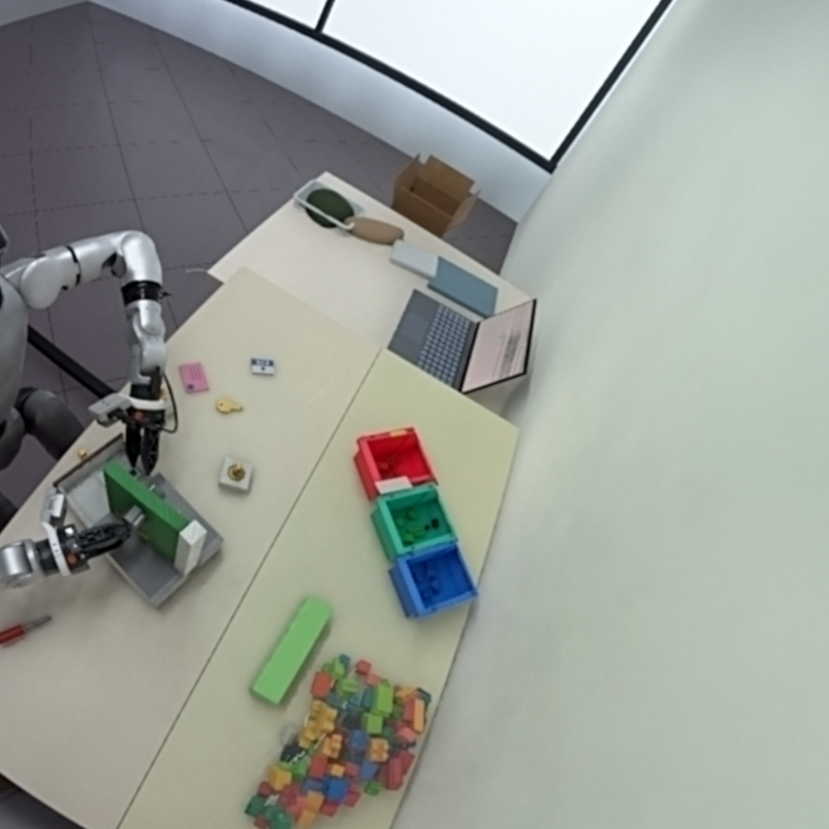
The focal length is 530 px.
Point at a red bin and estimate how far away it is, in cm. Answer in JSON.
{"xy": [421, 473], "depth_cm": 105.6}
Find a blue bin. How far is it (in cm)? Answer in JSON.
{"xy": [464, 584], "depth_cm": 93.2}
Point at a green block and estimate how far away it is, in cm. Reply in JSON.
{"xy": [289, 642], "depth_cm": 71.8}
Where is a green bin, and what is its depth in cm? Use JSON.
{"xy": [422, 498], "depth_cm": 97.7}
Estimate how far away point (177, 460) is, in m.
0.868
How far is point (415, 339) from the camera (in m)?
1.491
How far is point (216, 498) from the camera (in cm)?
85.9
